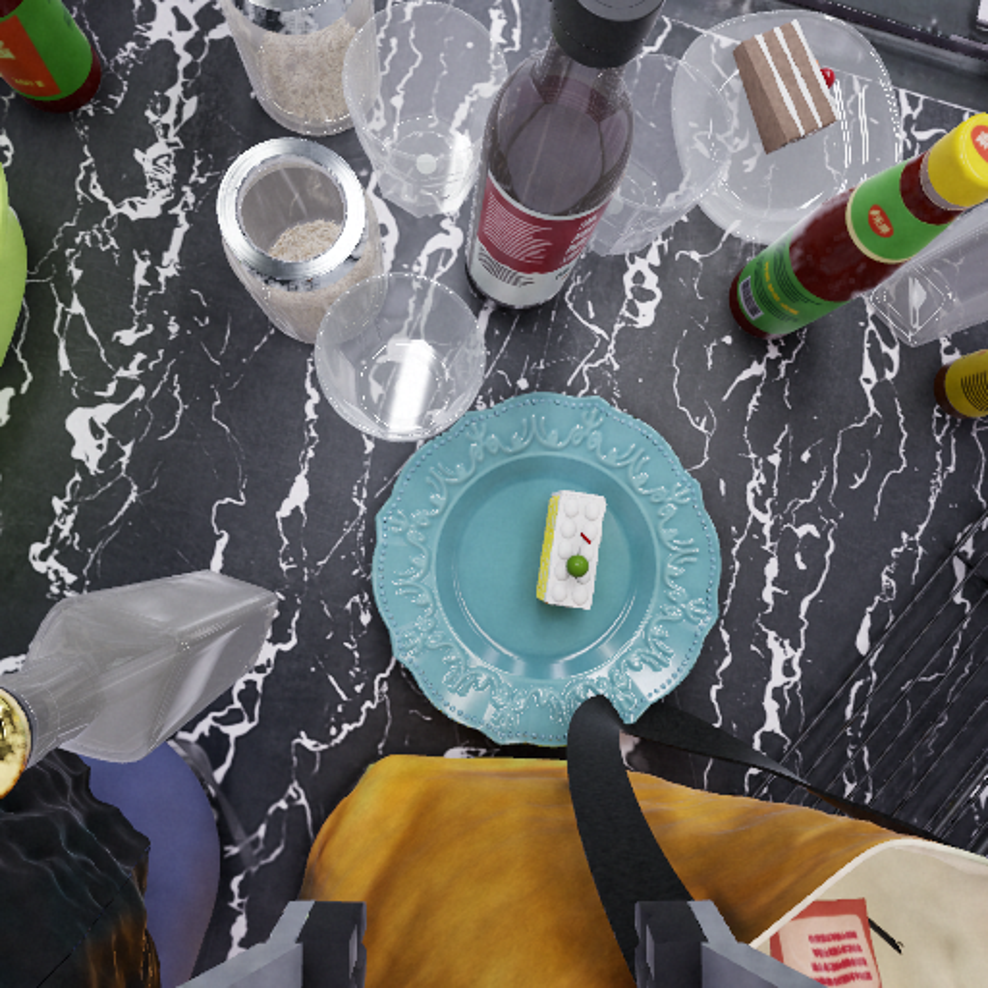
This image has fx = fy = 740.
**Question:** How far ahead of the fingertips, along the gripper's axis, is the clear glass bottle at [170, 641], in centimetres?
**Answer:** Approx. 12 cm

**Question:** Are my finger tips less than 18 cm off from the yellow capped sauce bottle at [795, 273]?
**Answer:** No

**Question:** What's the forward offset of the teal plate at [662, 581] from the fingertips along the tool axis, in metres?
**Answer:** Approx. 0.30 m

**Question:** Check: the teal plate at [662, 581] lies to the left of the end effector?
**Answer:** No

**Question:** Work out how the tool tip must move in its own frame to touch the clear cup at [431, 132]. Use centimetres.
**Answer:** Left 4 cm, up 32 cm, forward 29 cm

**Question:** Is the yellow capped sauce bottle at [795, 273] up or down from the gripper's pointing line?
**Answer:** Up

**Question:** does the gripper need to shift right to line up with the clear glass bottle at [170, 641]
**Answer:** No

